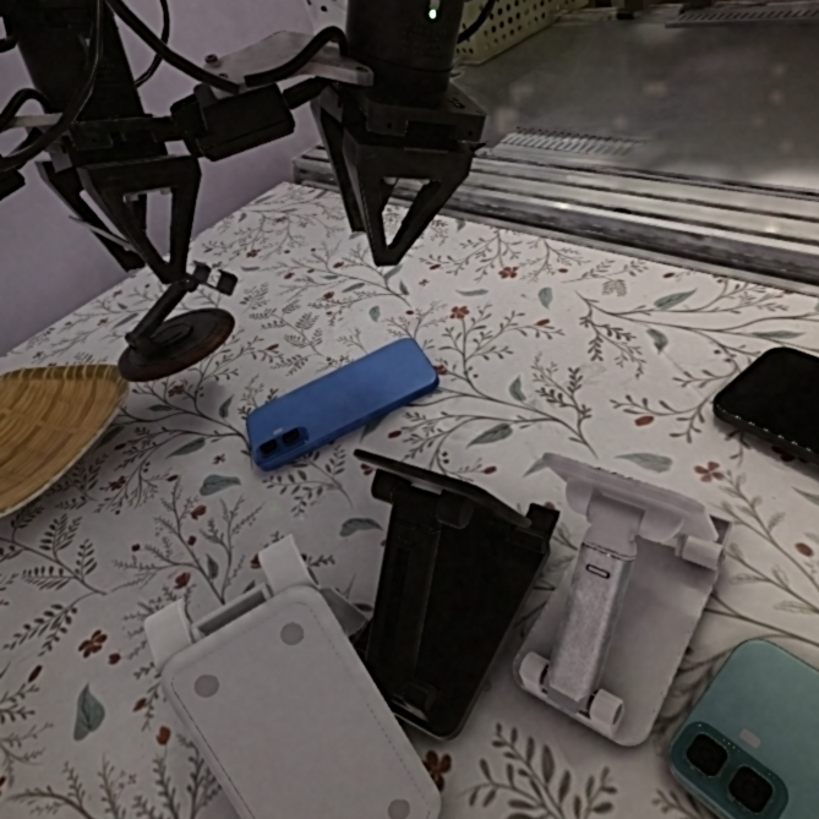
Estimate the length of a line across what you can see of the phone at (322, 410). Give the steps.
True size ≈ 14.7 cm
Edges: (251, 446), (427, 358)
Size in pixels = √((427 - 251)² + (446 - 358)²) = 197 px
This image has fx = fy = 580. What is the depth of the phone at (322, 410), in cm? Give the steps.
Depth = focal length · true size / size in pixels = 580 · 14.7 / 197 = 43.3 cm
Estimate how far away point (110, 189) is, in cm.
35.1
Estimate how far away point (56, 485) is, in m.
0.473
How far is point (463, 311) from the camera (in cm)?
49.1
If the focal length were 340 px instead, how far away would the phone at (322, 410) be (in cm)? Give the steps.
Depth = focal length · true size / size in pixels = 340 · 14.7 / 197 = 25.4 cm
